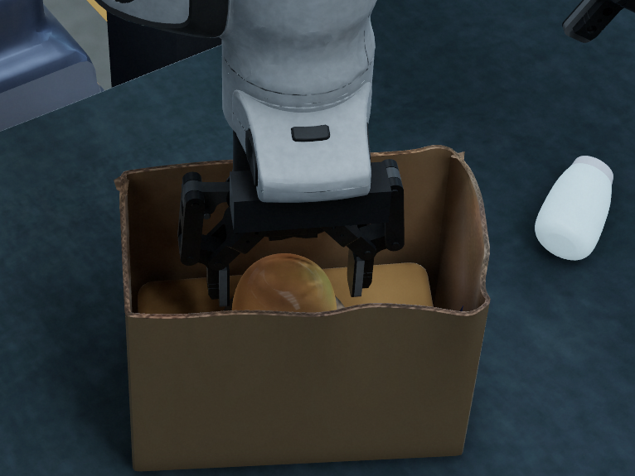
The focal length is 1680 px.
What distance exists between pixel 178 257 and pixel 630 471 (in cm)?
34.8

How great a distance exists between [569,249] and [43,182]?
1.367ft

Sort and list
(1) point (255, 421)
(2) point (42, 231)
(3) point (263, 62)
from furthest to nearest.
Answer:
(2) point (42, 231), (1) point (255, 421), (3) point (263, 62)

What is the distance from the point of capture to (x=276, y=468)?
1.15 m

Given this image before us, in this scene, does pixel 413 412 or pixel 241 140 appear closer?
pixel 241 140

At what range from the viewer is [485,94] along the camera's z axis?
143.4 cm

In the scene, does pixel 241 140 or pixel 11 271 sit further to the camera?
pixel 11 271

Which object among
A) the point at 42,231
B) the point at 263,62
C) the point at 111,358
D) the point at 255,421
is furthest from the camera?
the point at 42,231

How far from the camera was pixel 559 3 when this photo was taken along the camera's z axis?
5.005 ft

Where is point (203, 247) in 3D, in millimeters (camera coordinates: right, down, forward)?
(-73, 6, 1074)

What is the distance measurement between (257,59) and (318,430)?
301 millimetres

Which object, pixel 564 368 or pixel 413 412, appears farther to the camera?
pixel 564 368

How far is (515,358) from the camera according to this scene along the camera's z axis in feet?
4.04

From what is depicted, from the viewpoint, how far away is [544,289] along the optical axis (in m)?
1.28

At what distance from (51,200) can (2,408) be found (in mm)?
209

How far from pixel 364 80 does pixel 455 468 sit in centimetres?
32.3

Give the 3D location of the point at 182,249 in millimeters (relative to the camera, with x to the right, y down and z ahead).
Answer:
(-85, 7, 1063)

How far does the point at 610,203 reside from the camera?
134.8 centimetres

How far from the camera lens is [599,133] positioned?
1.41 meters

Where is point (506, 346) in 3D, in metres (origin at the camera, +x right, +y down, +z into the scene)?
(0.139, 0.080, 1.237)

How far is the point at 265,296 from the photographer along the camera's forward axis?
43.42 inches

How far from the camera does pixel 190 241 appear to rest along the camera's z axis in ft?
3.47

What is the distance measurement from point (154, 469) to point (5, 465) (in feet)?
0.34
